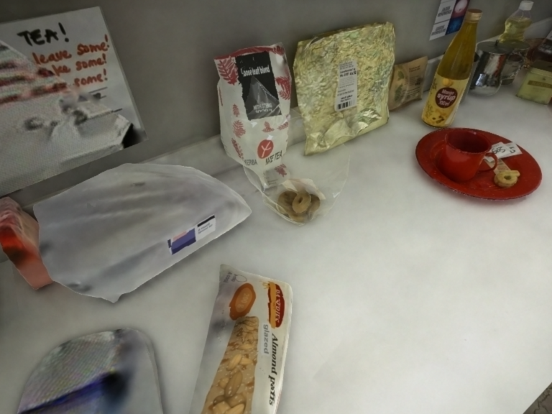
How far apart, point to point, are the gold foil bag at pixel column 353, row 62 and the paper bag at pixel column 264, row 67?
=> 0.291 metres
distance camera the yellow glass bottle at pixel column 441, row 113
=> 0.874 metres
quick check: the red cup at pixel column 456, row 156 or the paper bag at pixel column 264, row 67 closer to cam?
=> The paper bag
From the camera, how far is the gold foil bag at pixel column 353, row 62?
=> 0.788 metres
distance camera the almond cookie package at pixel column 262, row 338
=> 0.437 metres
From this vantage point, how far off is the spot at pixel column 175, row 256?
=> 0.572 metres
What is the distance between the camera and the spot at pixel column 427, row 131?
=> 0.901 metres
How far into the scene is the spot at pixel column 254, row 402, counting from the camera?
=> 0.382 metres
